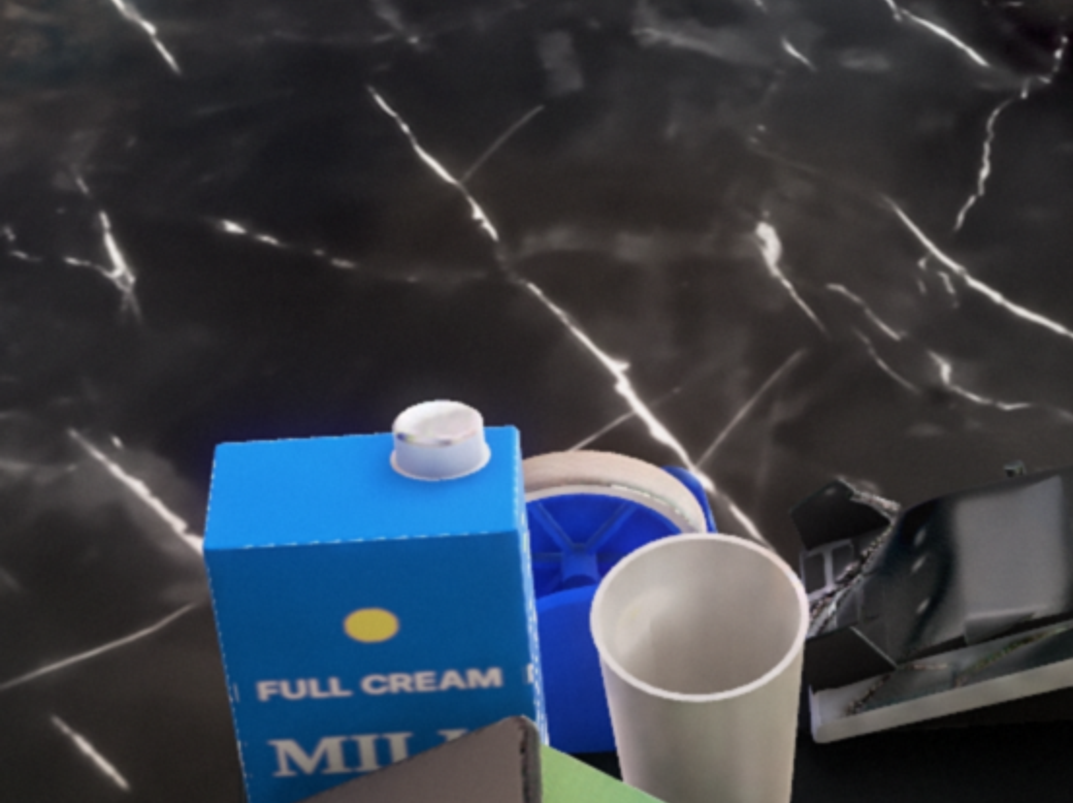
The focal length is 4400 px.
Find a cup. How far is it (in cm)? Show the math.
Location: (670, 652)
Edge pixels: (603, 681), (798, 701)
Apparent size = sqrt((798 - 603)^2 + (701 - 681)^2) = 196 px
Real size: about 6.2 cm
Distance from the camera = focal length * real size / apparent size = 4400 * 6.2 / 196 = 139.2 cm
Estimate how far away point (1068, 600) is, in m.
1.441
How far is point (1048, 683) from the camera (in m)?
1.440
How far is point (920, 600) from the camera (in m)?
1.464
